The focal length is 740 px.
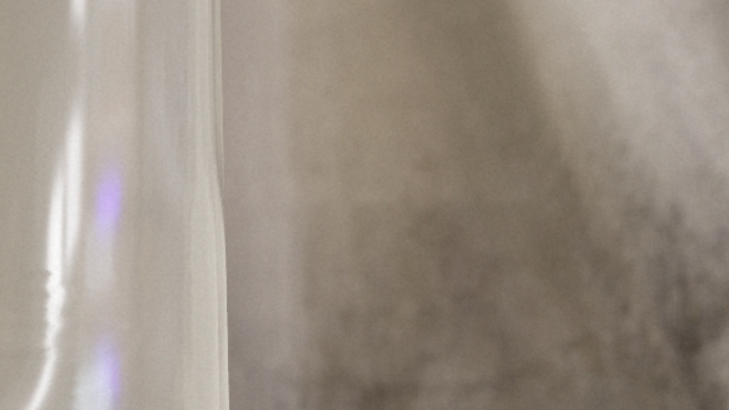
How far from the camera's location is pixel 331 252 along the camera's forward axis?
0.523ft

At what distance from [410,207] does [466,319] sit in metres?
0.03

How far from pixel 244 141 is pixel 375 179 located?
0.096 feet

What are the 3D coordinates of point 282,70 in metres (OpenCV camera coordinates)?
(-0.018, -0.029, 0.160)

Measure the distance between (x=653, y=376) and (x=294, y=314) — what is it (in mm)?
77

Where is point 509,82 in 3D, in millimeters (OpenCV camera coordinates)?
(31, -27, 166)

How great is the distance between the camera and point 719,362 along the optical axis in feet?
0.54

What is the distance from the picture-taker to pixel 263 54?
160mm

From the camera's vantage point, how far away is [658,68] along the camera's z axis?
159 mm

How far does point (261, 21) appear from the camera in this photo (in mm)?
160

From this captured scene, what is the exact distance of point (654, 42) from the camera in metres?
0.16

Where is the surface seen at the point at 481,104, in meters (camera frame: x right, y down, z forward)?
(0.025, -0.022, 0.165)

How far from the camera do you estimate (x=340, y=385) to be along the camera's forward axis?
15.8 centimetres

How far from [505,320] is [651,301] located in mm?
31

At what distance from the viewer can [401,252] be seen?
161 mm

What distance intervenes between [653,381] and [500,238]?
44 millimetres

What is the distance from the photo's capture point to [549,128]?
16.6cm
